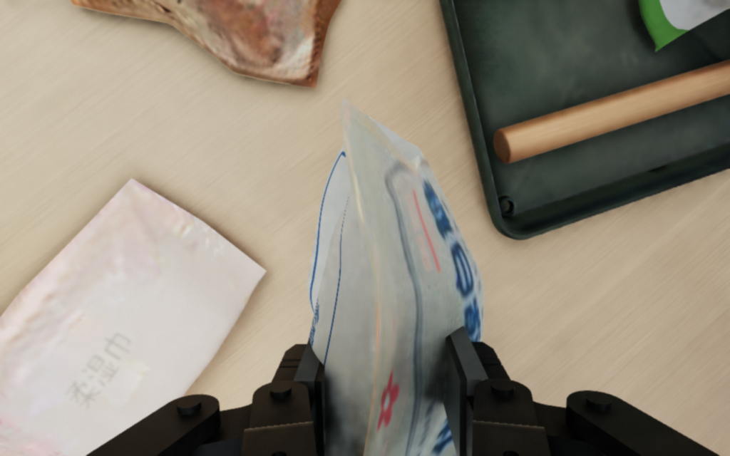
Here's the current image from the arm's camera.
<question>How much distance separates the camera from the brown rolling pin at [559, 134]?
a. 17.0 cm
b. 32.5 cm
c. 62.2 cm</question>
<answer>b</answer>
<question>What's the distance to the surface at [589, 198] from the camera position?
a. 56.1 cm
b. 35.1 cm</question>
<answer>b</answer>
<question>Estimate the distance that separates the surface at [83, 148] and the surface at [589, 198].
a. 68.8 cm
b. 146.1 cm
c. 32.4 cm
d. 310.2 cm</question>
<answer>c</answer>
